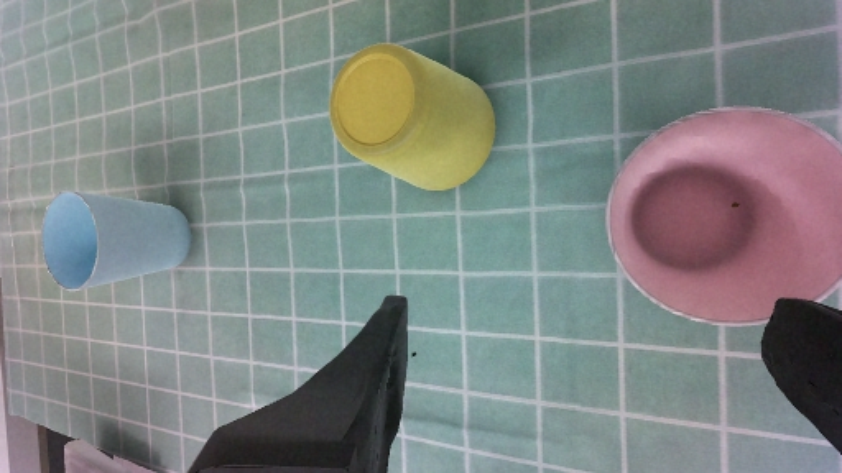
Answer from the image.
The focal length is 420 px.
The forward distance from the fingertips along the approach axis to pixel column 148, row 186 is 27.7 centimeters.
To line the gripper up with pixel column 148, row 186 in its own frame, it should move 31.8 centimeters to the left and 3.7 centimeters down.
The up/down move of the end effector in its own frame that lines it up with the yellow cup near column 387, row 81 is 6.2 centimeters up.
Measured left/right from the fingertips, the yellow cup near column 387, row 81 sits 6.8 centimeters to the left.
